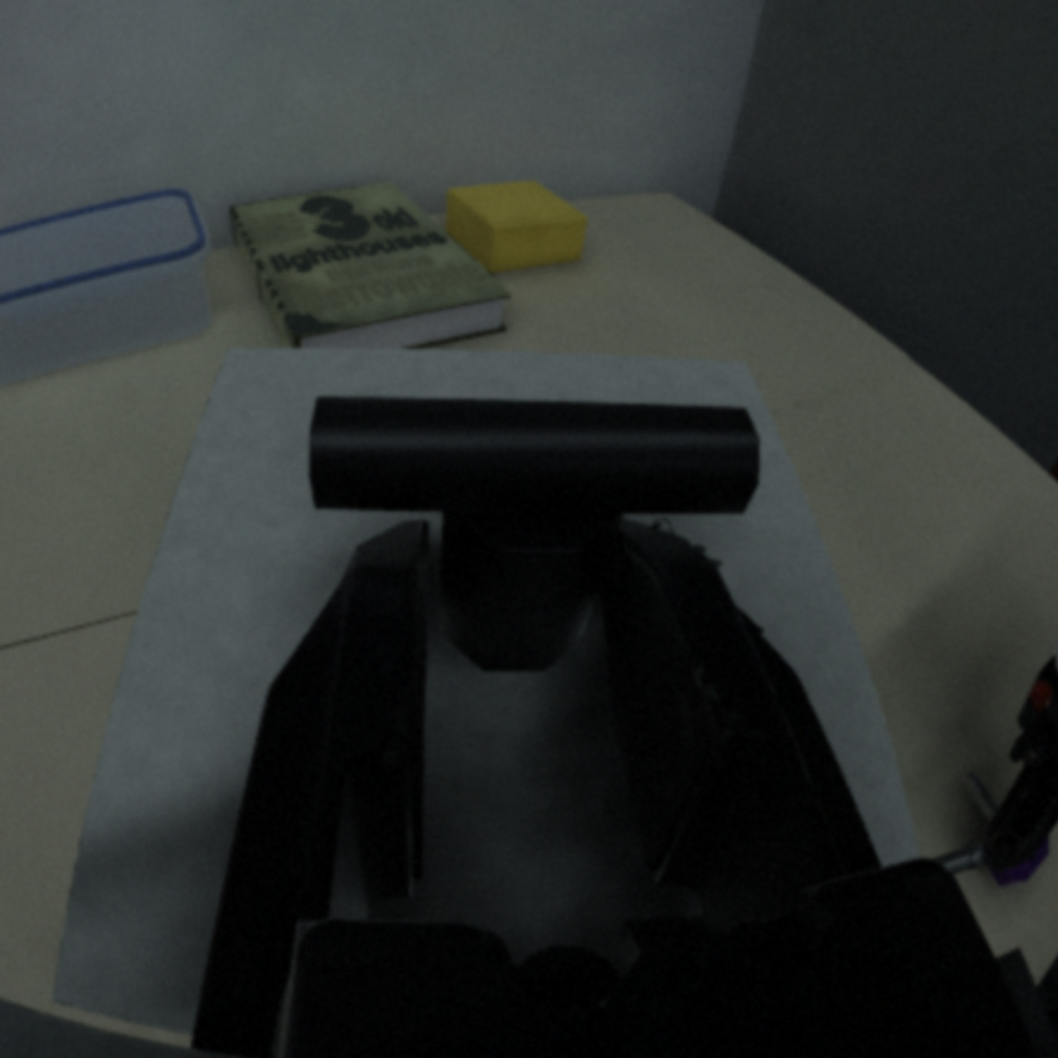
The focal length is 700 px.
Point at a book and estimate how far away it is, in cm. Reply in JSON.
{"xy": [366, 294], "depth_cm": 50.1}
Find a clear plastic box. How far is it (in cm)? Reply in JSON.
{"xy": [77, 247], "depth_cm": 47.0}
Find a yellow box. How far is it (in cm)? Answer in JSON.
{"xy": [507, 242], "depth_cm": 58.8}
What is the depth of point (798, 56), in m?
0.707
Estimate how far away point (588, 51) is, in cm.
67.7
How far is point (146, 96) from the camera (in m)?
0.537
